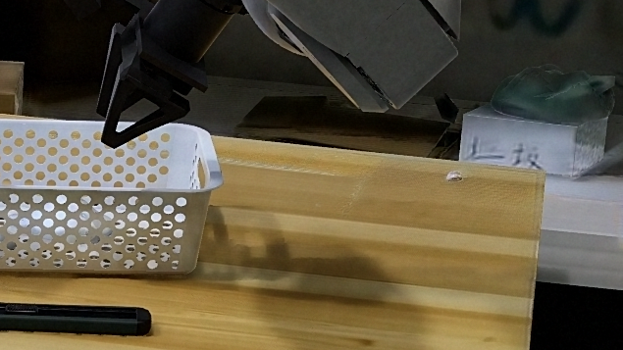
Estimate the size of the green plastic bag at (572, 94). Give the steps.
Real span ≈ 12.6 cm
Edges: (497, 87), (613, 99)
Apparent span = sqrt((613 - 497)^2 + (99 - 87)^2) = 117 px
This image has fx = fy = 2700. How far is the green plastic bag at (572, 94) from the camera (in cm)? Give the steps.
Distance from the camera = focal length * real span / apparent span = 2700 * 12.6 / 117 = 290.8 cm
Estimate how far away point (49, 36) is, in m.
3.112
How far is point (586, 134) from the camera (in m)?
2.919
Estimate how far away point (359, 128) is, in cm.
295.8
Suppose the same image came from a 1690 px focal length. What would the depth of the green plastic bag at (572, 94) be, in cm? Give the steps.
Distance from the camera = focal length * real span / apparent span = 1690 * 12.6 / 117 = 182.0 cm
